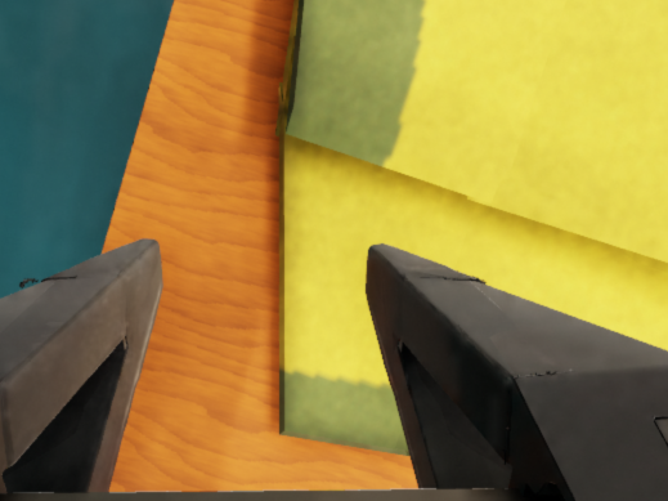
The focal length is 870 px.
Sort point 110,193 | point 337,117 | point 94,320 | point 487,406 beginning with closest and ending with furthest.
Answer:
point 487,406
point 94,320
point 337,117
point 110,193

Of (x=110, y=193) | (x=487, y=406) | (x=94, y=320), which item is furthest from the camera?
(x=110, y=193)

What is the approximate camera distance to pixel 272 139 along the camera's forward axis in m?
0.203

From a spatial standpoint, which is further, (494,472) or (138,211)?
(138,211)

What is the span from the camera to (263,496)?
9.3 centimetres

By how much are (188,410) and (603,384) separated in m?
0.117

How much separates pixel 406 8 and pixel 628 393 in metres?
0.123

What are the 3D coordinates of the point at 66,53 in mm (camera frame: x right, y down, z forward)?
(-96, -70, 307)

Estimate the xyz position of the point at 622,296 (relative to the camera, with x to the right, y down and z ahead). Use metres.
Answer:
(0.063, 0.010, 0.197)

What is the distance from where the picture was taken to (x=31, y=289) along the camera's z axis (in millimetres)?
129

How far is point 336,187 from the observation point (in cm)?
19.7

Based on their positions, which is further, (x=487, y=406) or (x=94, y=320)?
(x=94, y=320)

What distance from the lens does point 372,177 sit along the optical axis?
19.8cm

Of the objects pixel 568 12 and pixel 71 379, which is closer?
pixel 71 379

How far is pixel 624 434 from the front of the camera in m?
0.089

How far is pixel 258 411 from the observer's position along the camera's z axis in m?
0.194

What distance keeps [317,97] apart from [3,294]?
0.159 meters

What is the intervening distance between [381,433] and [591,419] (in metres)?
0.104

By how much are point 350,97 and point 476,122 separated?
0.028 m

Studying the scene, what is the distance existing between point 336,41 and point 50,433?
10.5 centimetres

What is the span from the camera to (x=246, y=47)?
0.205 metres

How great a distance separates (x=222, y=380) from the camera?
0.194 metres

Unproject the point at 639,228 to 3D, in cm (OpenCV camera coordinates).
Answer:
(6.4, -0.5, 18.9)
